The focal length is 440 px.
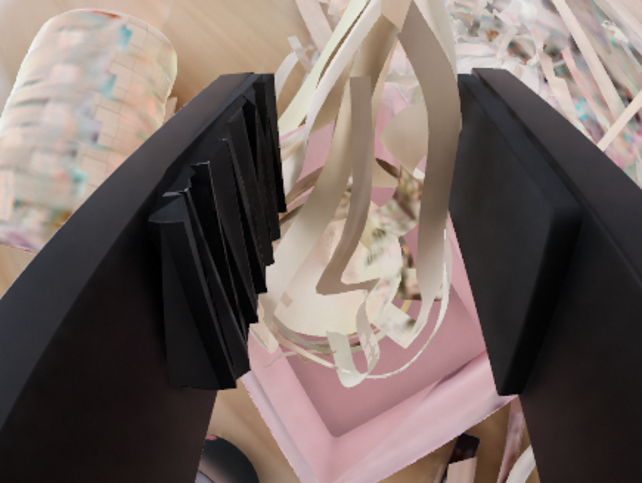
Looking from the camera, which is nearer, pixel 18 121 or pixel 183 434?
pixel 183 434

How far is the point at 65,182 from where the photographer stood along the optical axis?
148 millimetres

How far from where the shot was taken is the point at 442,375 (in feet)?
0.59

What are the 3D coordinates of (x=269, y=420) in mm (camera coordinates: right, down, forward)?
(-16, 53, 124)

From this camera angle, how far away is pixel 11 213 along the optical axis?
5.52 inches

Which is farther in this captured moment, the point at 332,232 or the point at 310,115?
the point at 332,232

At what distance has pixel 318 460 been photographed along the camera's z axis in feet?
0.44

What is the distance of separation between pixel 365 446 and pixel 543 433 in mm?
116

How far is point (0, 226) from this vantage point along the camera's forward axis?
139 mm

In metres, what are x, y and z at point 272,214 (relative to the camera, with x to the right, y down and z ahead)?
(-0.009, -0.005, 0.078)

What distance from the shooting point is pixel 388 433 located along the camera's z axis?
0.14 m

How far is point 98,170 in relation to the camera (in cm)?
15.6

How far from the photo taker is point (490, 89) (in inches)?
2.34

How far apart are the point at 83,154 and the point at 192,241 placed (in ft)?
0.46

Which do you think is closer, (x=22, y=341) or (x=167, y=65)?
(x=22, y=341)

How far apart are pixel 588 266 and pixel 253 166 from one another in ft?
0.15

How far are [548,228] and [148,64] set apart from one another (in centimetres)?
18.4
